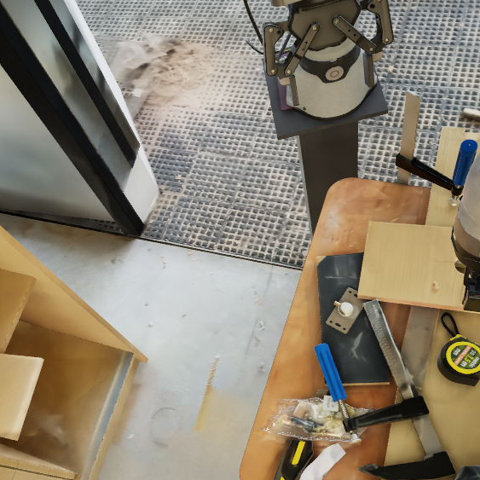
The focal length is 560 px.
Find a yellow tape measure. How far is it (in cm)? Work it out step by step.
Position in the image: (451, 363)
Opposite edges: (439, 370), (468, 339)
Span in pixels = √((468 − 439)² + (370 − 339)²) = 42 px
Physical span ≈ 6.5 cm
Distance from the camera = focal length × physical span ÷ span in pixels = 560 × 6.5 ÷ 42 = 86.7 cm
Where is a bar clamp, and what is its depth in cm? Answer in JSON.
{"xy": [411, 404], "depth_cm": 87.6}
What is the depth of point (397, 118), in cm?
209.2
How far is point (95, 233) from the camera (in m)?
2.237
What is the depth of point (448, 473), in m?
0.823
